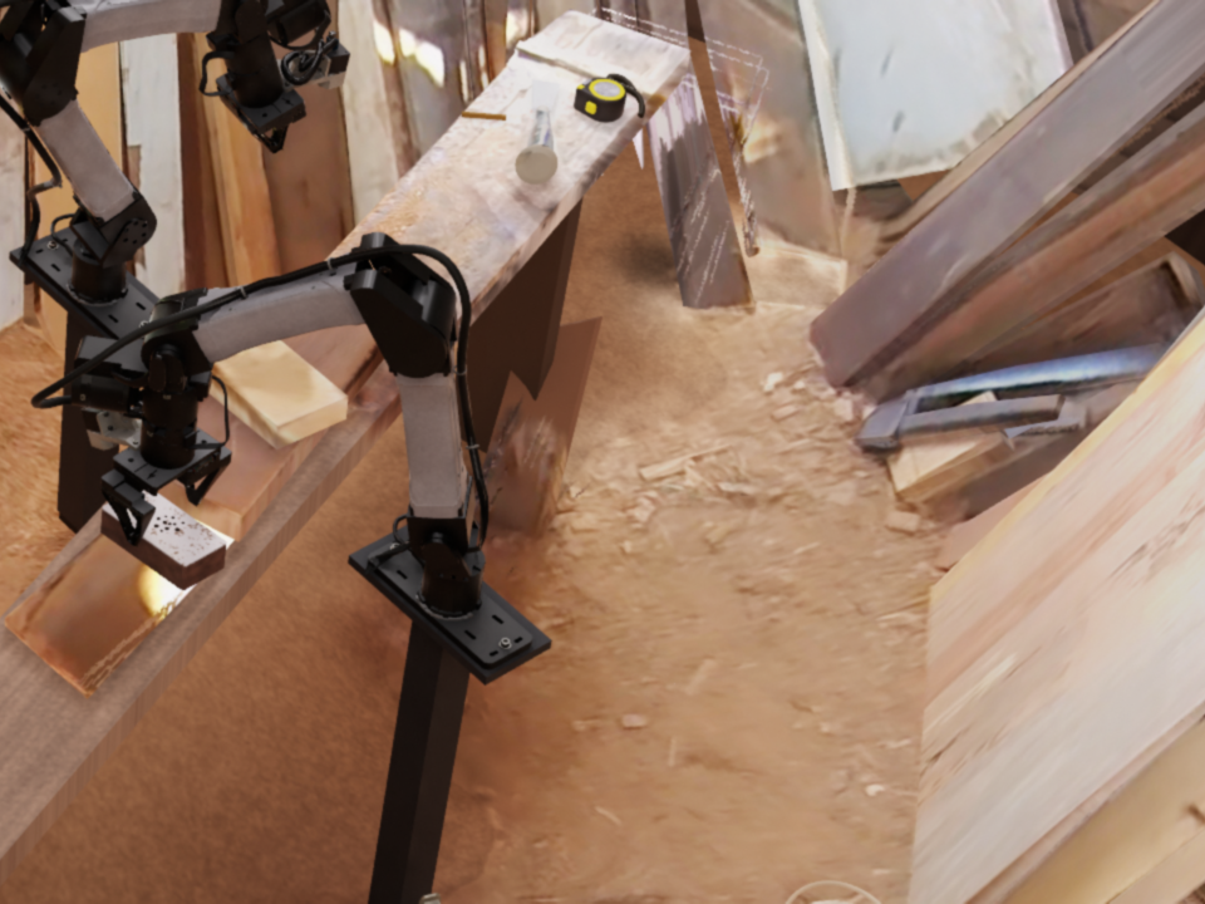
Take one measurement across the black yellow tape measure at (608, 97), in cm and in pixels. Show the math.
Physical size ≈ 8.6 cm
Edge pixels: (573, 103), (640, 93)
Size in the image = √((640 − 573)² + (103 − 93)²) = 68 px
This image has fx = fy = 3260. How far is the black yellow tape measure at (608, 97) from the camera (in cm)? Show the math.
Distance from the camera = focal length × physical size ÷ size in the image = 3260 × 8.6 ÷ 68 = 412.3 cm
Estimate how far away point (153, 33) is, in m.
3.54
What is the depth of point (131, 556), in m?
3.46
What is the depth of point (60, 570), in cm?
343.5
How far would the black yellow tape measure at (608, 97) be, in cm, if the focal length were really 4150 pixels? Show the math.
Distance from the camera = focal length × physical size ÷ size in the image = 4150 × 8.6 ÷ 68 = 524.9 cm
